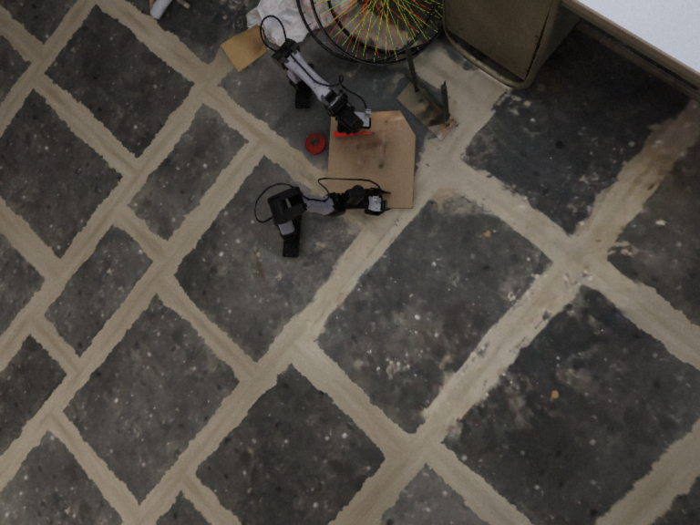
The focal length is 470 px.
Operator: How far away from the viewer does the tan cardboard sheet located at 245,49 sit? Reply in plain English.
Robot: Around 219 cm.
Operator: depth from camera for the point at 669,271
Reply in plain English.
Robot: Close to 171 cm.
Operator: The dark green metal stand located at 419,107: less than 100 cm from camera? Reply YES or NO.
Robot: NO
